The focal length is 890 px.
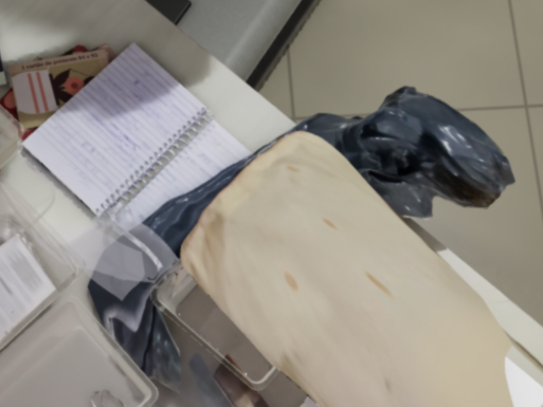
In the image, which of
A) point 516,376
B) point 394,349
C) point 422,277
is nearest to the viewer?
point 394,349

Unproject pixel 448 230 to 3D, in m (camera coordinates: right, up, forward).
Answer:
(0.325, -0.051, 1.622)

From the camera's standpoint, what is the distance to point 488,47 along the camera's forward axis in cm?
172.6

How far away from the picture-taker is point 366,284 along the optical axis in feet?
2.168

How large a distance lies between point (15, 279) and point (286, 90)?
38.43 inches

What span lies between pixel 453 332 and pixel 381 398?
8.5cm

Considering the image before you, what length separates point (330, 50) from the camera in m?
1.713

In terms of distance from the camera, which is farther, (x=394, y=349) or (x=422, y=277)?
(x=422, y=277)

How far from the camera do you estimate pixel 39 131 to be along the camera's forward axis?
84.7cm

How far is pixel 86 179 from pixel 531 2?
3.970 feet

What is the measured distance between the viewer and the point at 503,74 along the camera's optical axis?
1711 mm

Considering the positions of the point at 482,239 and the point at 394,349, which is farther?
the point at 482,239

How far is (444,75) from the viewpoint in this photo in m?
1.706

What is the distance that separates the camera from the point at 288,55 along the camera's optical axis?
1707 millimetres

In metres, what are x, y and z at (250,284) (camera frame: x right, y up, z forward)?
(-0.016, -0.061, 0.666)

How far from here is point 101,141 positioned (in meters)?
0.847

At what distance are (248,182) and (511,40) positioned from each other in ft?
3.913

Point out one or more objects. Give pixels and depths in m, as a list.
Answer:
- illustrated card (48, 76): 0.868 m
- clear plastic container (77, 344): 0.804 m
- beige sheet (369, 298): 0.657 m
- spiral notebook (94, 166): 0.840 m
